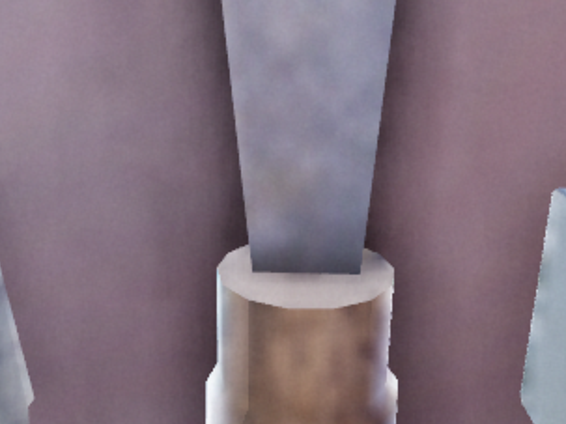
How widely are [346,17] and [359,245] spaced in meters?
0.026

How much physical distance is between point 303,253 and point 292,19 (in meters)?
0.027

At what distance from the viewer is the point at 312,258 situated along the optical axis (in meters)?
0.076

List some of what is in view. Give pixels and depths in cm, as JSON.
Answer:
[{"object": "wooden-handled blade", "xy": [284, 342], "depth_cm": 7.0}]

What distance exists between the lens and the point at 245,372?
0.241ft

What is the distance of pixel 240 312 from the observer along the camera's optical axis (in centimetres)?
7.2

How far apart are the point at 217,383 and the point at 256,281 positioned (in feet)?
0.051

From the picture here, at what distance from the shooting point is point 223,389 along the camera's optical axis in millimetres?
78

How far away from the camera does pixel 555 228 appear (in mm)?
61

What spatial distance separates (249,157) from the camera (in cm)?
7.3

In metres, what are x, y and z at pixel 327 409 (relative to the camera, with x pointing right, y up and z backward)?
(0.005, -0.022, -0.072)

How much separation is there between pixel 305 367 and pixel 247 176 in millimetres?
22

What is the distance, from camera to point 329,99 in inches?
2.76

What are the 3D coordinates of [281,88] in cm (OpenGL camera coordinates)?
(0.0, 1.4, -7.0)

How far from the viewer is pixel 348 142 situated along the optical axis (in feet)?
0.235
